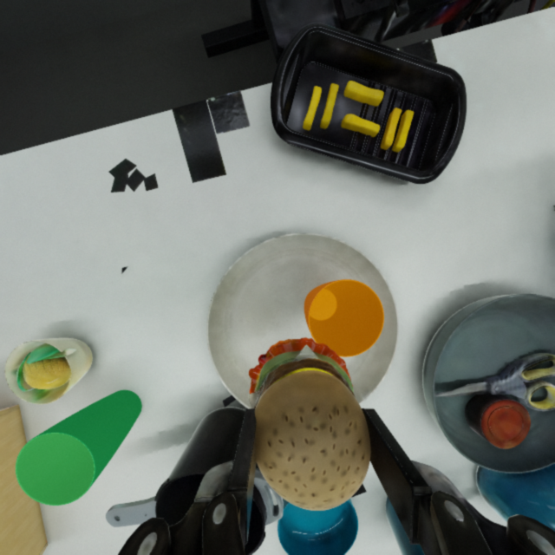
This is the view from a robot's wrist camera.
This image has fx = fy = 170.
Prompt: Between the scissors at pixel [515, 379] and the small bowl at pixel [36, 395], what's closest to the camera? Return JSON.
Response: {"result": "small bowl"}

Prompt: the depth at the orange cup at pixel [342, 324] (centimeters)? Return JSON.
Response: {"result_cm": 22}

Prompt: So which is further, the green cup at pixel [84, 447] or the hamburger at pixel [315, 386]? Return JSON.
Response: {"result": "green cup"}

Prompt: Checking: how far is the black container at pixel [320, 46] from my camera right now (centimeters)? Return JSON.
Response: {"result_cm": 22}

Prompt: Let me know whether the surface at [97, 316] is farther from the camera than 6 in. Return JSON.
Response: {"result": true}

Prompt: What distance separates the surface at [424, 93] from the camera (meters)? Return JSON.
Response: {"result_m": 0.24}

